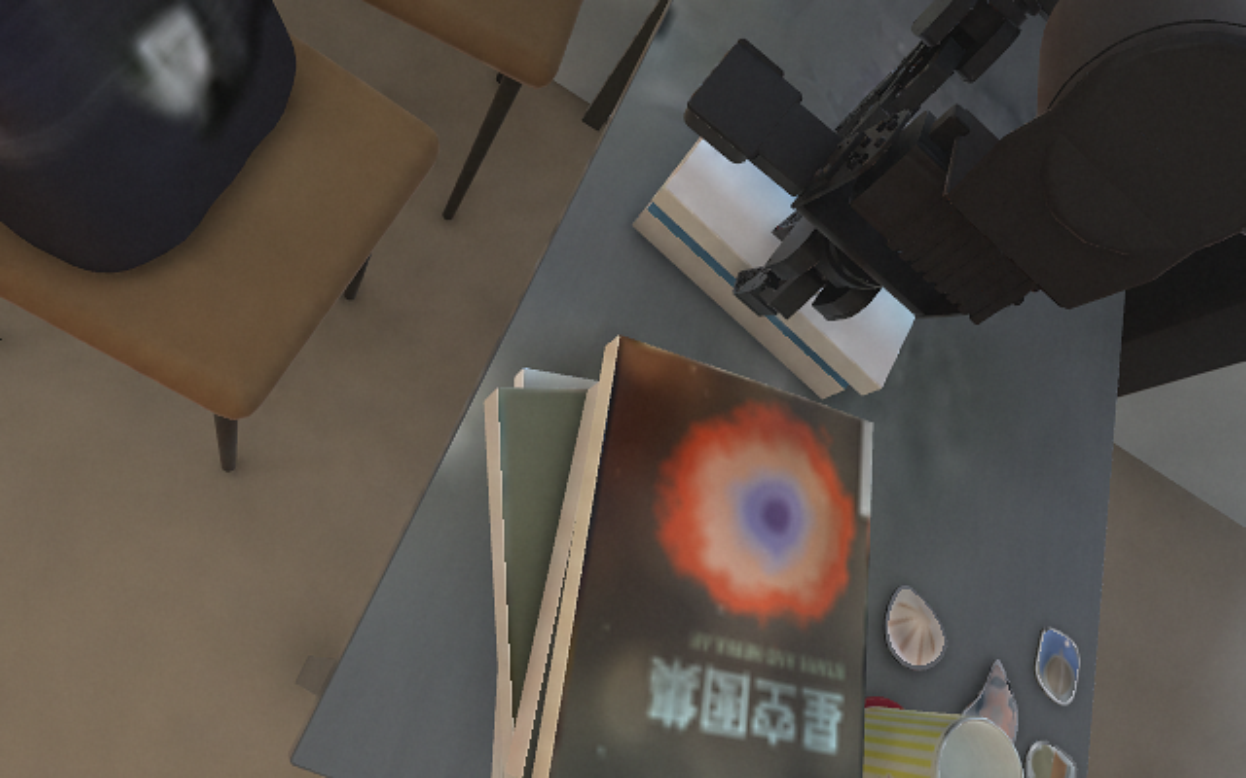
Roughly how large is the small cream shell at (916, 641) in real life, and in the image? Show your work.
True size ≈ 6.3 cm
Opposite edges: (892, 593), (929, 667)
Size in the image = √((929 − 892)² + (667 − 593)²) = 83 px
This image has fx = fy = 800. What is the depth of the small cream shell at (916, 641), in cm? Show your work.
Distance = focal length × true size ÷ size in the image = 800 × 6.3 ÷ 83 = 60.7 cm
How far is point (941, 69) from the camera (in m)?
0.568
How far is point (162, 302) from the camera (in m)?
0.737
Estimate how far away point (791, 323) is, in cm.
62.8
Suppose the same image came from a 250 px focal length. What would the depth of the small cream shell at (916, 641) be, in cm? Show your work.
Distance = focal length × true size ÷ size in the image = 250 × 6.3 ÷ 83 = 19.0 cm
